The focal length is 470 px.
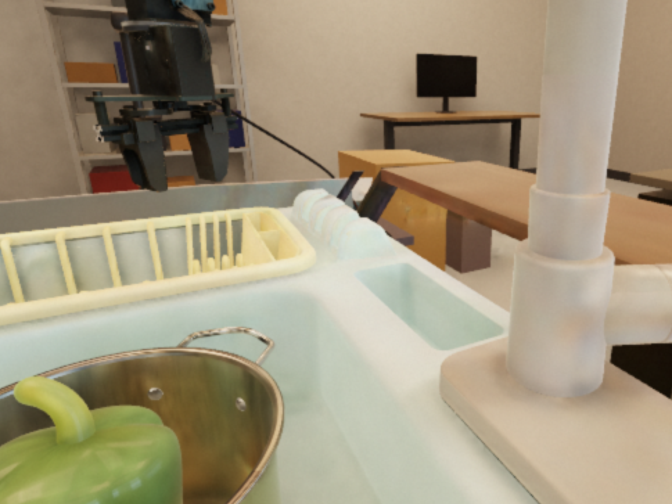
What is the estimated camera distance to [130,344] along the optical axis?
23.3 centimetres

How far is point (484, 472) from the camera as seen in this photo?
0.12m

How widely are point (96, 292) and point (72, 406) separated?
0.332ft

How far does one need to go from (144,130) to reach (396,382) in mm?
264

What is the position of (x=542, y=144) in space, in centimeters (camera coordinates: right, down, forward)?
(5.6, -2.9, 11.5)

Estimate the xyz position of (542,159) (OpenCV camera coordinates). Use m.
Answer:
(0.057, -0.025, 0.116)

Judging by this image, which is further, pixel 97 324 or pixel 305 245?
pixel 305 245

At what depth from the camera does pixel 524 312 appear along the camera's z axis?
0.414 ft

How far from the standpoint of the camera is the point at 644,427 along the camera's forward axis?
10.9cm

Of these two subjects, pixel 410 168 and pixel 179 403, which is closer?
pixel 179 403

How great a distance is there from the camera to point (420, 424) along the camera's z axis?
5.38 inches

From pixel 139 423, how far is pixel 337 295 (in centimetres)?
9.8

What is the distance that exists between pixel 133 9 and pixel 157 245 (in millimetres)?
155

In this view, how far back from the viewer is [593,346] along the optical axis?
4.73 inches

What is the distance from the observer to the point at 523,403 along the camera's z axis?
12.5 centimetres

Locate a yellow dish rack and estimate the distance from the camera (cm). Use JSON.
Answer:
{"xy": [288, 247], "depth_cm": 29.8}

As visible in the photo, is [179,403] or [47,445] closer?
[47,445]

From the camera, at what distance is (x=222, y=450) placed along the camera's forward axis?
18.9 centimetres
